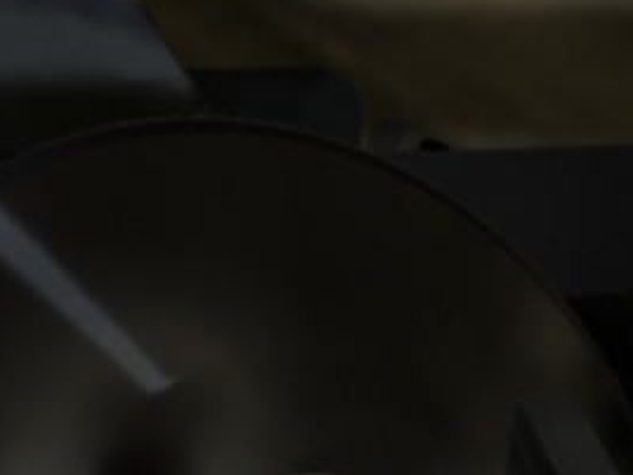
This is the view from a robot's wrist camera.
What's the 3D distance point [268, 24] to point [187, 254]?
Roughly 36.6 inches
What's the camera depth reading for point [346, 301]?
Roughly 7.9 inches
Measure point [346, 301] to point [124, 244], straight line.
Roughly 1.2 inches
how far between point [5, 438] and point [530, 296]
Roughly 3.4 inches
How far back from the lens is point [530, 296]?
Roughly 8.9 inches
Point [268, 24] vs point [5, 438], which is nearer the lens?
Point [5, 438]
